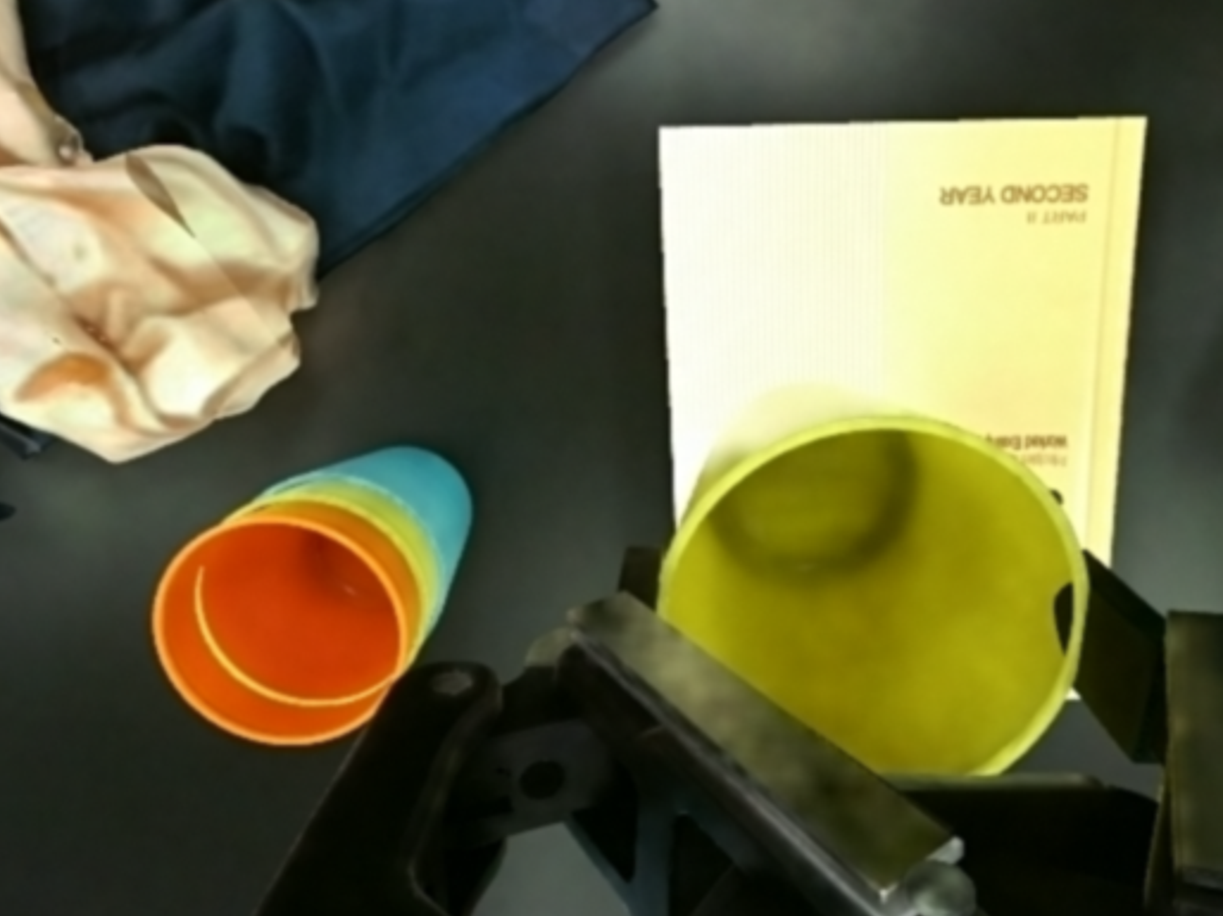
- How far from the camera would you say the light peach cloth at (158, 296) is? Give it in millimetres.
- 304 mm
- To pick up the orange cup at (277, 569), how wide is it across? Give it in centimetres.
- 8.0 cm
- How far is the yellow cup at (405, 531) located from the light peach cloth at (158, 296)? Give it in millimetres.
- 129 mm
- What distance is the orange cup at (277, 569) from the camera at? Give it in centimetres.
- 32.2 cm
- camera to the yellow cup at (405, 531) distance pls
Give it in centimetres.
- 28.6 cm
